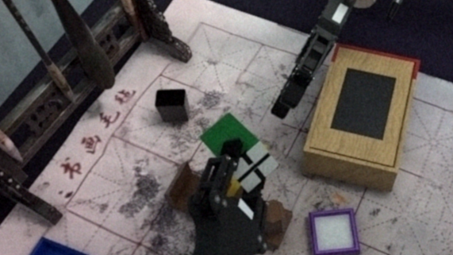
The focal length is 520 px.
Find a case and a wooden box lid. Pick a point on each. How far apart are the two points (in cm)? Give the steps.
Case: at (341, 168), depth: about 58.3 cm
Wooden box lid: at (372, 81), depth: about 61.7 cm
Gap in the image plane: about 10.7 cm
Depth gap = 61.7 - 58.3 = 3.4 cm
Distance = sqrt(gap in the image plane^2 + depth gap^2) = sqrt(10.7^2 + 3.4^2) = 11.2 cm
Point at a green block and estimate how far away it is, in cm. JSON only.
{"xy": [217, 134], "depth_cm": 49.2}
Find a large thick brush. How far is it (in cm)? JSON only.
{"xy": [78, 37], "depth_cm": 53.5}
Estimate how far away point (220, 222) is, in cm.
40.9
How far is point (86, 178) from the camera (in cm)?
61.5
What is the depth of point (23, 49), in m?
0.69
